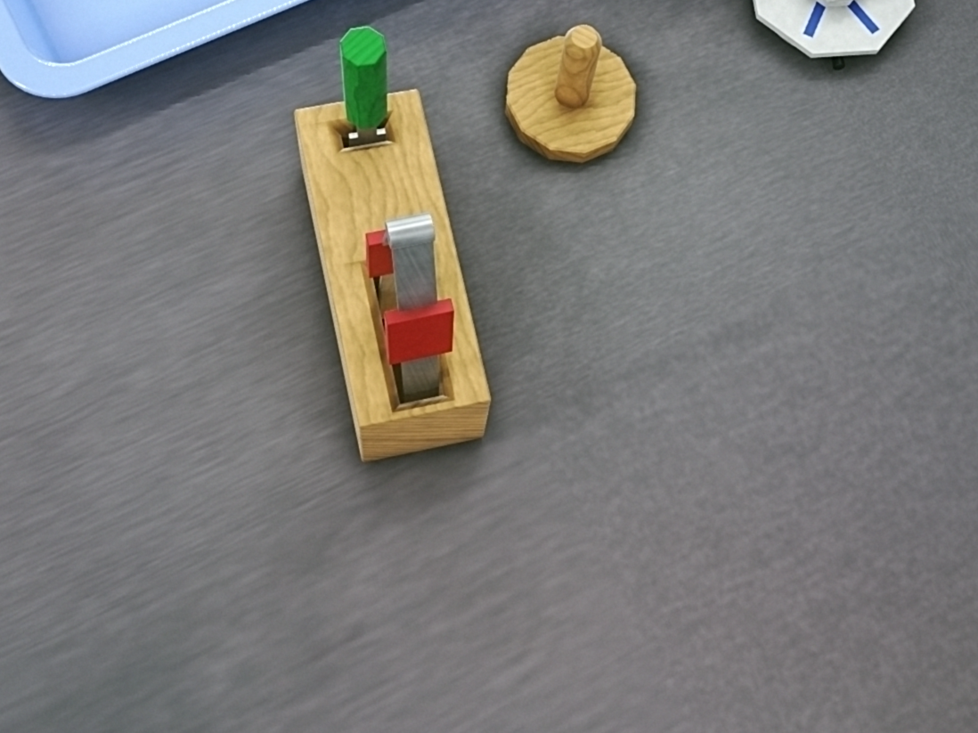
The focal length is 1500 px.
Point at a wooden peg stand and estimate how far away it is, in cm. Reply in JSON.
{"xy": [564, 78], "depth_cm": 65.5}
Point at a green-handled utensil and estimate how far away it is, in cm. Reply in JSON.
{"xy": [363, 112], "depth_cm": 57.6}
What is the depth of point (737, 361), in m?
0.654
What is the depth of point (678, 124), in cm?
69.1
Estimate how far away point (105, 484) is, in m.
0.611
